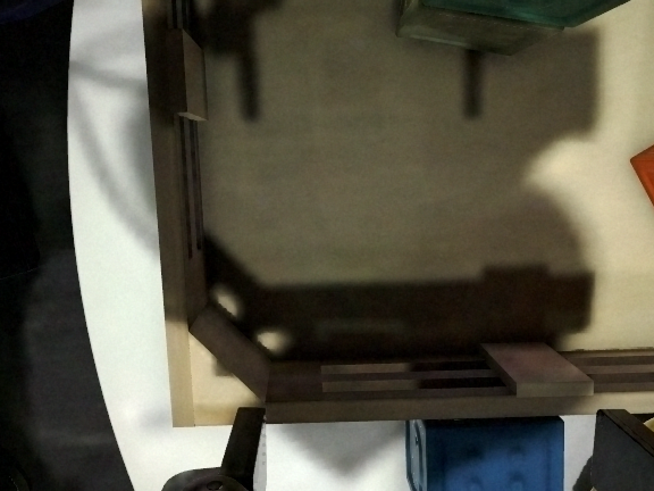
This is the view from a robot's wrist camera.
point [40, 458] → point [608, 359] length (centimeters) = 107.8
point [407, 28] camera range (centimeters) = 23.7
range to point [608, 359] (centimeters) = 27.2
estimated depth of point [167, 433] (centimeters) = 28.3
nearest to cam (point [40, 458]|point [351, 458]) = point [351, 458]
